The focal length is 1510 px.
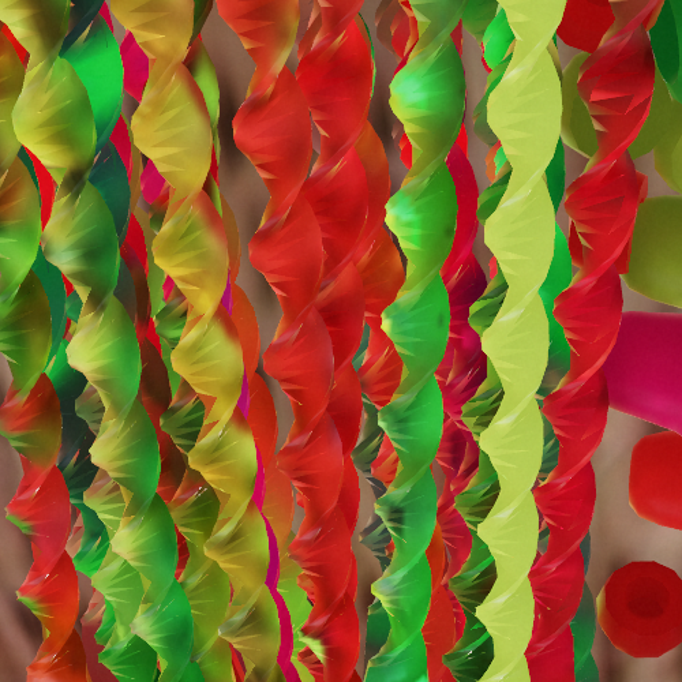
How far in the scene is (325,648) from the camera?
25.8cm

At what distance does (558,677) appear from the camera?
0.885ft

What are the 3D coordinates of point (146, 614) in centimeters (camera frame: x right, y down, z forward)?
(-3.2, 4.5, 25.0)

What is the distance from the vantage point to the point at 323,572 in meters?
0.246

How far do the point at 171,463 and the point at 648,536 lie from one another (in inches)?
3.76

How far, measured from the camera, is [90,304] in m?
0.215

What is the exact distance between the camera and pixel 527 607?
0.822ft

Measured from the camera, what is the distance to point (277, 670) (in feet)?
0.881

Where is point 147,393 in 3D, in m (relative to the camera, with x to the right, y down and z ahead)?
(-0.031, 0.009, 0.249)

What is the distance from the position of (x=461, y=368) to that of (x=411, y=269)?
2.4 cm

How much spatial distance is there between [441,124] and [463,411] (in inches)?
2.02

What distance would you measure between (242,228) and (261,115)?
59mm

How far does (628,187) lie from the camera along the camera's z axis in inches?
8.34

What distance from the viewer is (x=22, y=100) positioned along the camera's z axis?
0.195m
